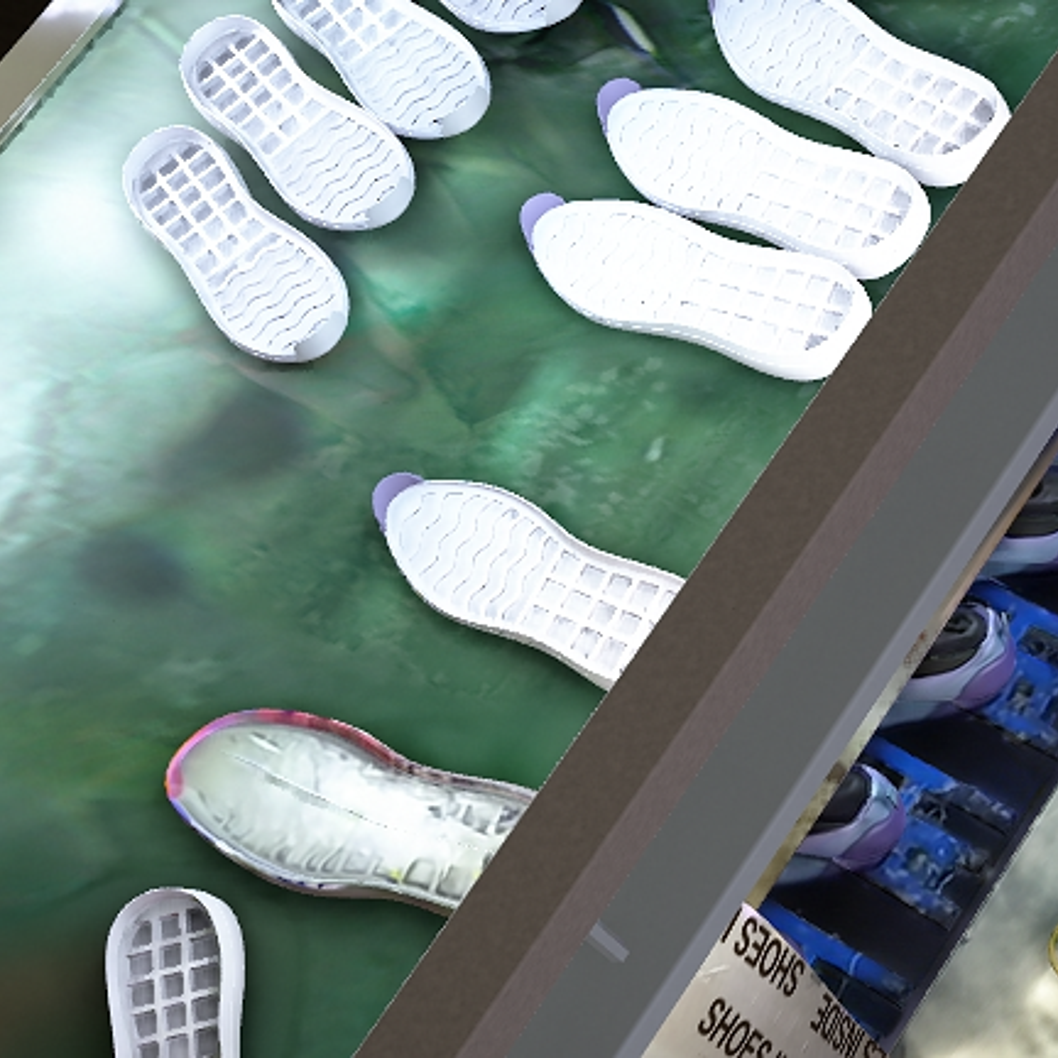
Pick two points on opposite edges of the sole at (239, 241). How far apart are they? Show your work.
Actual span ~ 6.6 cm
Opposite edges: (193, 285), (269, 213)
Apparent span = sqrt((269 - 193)**2 + (285 - 213)**2) = 105 px
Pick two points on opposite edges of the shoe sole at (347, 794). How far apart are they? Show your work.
Actual span ~ 9.1 cm
Opposite edges: (312, 893), (369, 735)
Apparent span = sqrt((369 - 312)**2 + (893 - 735)**2) = 168 px
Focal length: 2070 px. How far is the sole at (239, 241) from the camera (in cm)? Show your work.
Distance from the camera = focal length * actual span / apparent span = 2070 * 6.6 / 105 = 130.1 cm
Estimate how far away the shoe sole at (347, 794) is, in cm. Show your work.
Distance from the camera = focal length * actual span / apparent span = 2070 * 9.1 / 168 = 112.1 cm
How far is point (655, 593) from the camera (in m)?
1.14
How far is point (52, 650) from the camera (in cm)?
123.5
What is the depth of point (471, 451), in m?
1.23
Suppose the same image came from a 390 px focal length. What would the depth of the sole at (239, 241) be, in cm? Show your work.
Distance from the camera = focal length * actual span / apparent span = 390 * 6.6 / 105 = 24.5 cm
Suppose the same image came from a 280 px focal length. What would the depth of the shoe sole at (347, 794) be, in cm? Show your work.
Distance from the camera = focal length * actual span / apparent span = 280 * 9.1 / 168 = 15.2 cm
